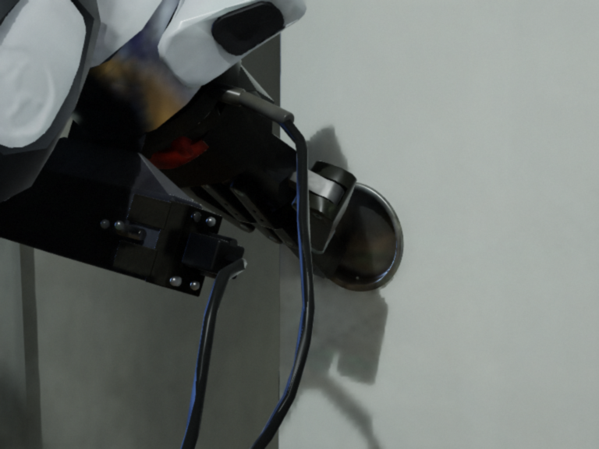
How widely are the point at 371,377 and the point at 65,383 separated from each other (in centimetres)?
45.2

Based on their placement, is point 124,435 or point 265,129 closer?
point 265,129

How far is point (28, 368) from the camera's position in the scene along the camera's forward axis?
1.171 meters

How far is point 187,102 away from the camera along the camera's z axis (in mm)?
668

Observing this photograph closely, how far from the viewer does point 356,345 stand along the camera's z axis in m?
0.829

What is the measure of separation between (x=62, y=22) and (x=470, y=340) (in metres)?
0.311

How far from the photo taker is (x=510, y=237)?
2.494ft

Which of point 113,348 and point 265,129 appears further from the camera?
point 113,348

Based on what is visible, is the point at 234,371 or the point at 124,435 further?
the point at 234,371

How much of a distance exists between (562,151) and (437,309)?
0.385 ft

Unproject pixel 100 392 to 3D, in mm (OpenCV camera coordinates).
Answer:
(-170, 143, 1252)

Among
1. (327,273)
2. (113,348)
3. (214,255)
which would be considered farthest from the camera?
(113,348)

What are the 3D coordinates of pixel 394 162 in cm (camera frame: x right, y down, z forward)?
(5.1, -3.3, 78.9)

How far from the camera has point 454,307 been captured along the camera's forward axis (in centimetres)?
78.8

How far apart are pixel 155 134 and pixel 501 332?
220mm

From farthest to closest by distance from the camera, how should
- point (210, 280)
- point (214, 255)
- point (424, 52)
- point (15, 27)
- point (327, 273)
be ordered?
point (210, 280) → point (327, 273) → point (424, 52) → point (214, 255) → point (15, 27)

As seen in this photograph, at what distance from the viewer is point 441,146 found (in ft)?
2.529

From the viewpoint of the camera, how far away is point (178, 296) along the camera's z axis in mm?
1327

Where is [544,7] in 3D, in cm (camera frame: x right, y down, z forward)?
(12.0, -10.7, 72.2)

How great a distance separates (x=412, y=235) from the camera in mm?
792

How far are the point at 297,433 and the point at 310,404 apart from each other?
0.072ft

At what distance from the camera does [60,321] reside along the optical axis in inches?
47.04

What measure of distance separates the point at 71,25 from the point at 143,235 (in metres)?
0.100
